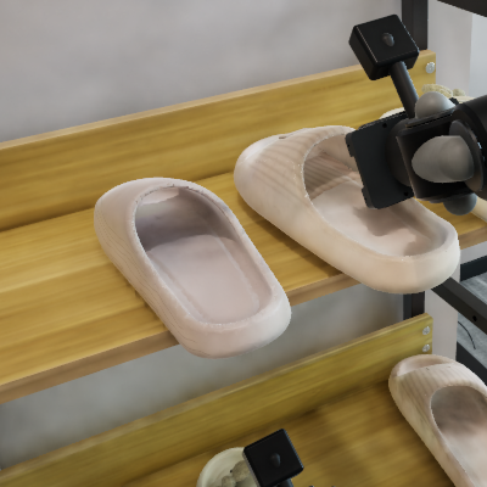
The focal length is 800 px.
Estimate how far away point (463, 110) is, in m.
0.483
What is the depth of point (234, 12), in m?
0.826
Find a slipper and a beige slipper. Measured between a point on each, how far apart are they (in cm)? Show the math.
Slipper: at (182, 248), depth ≈ 67.4 cm
Beige slipper: at (380, 251), depth ≈ 64.0 cm
Gap across the image ≈ 16.5 cm
Depth gap = 67.4 - 64.0 = 3.4 cm
Total distance = √(gap across the image² + depth gap²) = √(16.5² + 3.4²) = 16.8 cm
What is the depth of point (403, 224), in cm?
67.6
